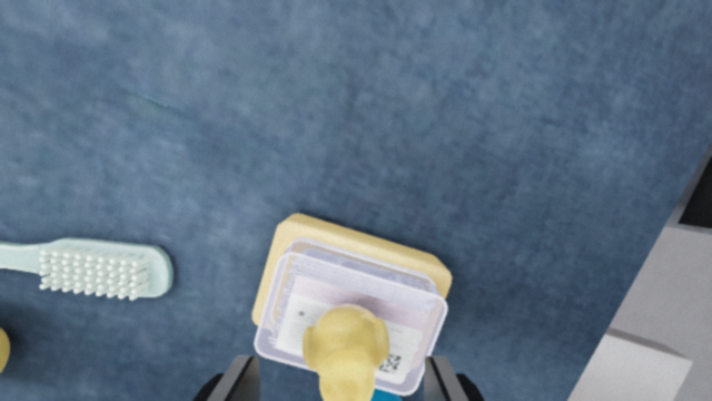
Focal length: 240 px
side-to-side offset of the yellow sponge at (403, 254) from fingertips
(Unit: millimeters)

34 millimeters right

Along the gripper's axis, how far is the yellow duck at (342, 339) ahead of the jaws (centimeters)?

0.8 centimeters

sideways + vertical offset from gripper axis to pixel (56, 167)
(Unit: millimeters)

198 millimeters left, 79 millimeters up

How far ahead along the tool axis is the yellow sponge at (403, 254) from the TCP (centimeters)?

6.0 centimeters

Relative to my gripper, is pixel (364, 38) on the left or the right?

right

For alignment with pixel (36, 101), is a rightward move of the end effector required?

nope

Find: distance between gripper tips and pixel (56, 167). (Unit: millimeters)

229 millimeters

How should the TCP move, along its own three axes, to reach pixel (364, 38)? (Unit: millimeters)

11 millimeters right, 161 millimeters up, 85 millimeters forward

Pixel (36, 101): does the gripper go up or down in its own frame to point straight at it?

up

